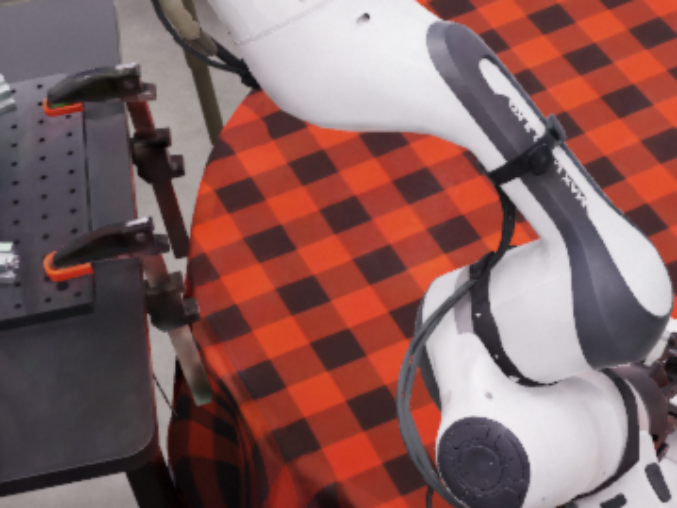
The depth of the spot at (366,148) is 1.81 meters.
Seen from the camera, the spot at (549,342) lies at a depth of 1.14 meters.
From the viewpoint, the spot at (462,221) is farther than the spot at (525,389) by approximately 0.54 meters.
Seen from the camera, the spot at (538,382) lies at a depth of 1.18 meters.
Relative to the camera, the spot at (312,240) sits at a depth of 1.73 meters.
